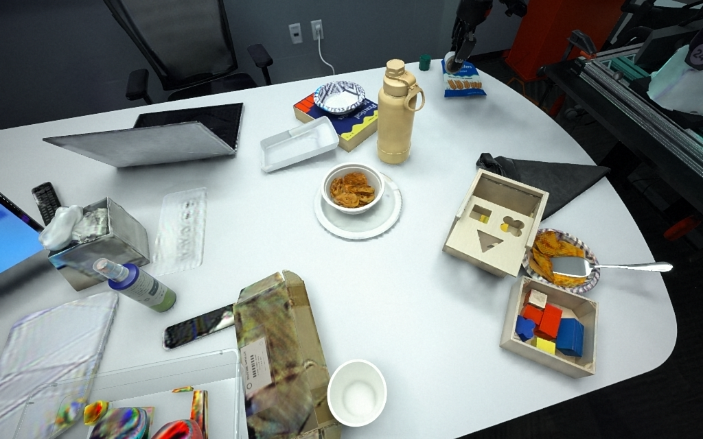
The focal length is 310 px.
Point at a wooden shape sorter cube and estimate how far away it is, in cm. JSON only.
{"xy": [460, 239], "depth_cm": 56.5}
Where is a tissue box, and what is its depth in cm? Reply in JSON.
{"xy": [68, 250], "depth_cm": 59.7}
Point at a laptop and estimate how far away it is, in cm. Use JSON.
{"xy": [165, 127], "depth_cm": 68.4}
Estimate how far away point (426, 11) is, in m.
2.03
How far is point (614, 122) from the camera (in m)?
0.76
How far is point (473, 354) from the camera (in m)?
0.57
